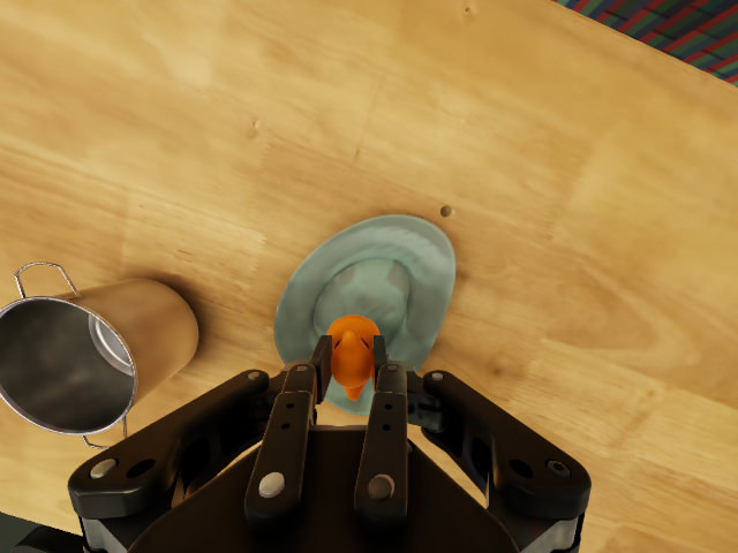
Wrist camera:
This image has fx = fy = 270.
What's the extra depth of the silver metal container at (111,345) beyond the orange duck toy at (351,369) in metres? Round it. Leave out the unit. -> 0.10
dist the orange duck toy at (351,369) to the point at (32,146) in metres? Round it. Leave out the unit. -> 0.30
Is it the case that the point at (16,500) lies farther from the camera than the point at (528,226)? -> Yes.
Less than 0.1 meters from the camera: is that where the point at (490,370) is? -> No.
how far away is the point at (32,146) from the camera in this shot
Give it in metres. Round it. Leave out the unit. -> 0.21
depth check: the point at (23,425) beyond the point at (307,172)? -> Yes.
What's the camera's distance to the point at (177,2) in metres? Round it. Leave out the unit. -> 0.19
